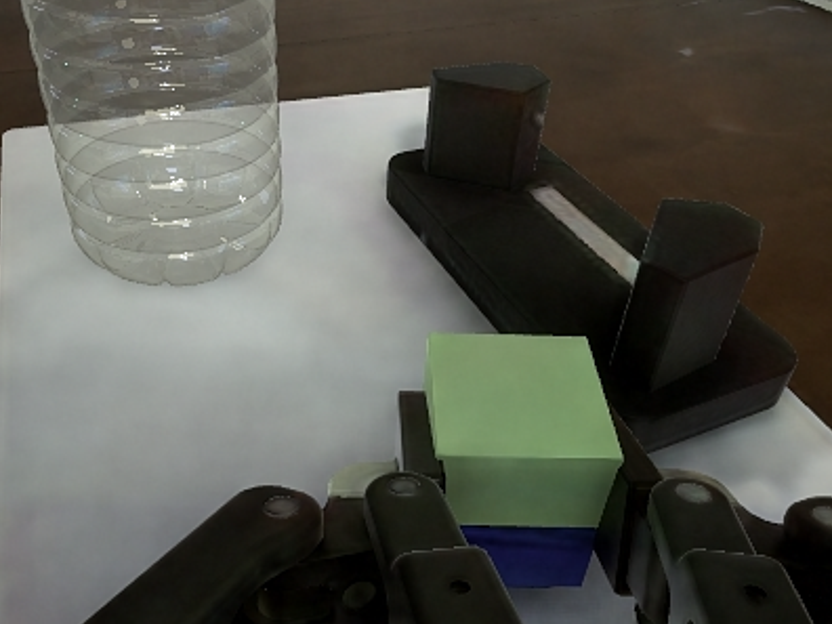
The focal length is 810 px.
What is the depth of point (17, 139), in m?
0.305
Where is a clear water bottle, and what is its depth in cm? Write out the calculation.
Position in the image: (179, 47)
Opposite edges: (40, 89), (277, 81)
Size in pixels = √((277 − 40)² + (89 − 81)²) = 237 px
Physical size ≈ 6.1 cm
Distance from the camera = focal length × physical size ÷ size in pixels = 810 × 6.1 ÷ 237 = 20.8 cm
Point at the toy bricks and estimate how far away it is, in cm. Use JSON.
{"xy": [536, 450], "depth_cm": 13.7}
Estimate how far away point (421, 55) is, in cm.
41.0
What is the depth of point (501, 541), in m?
0.150
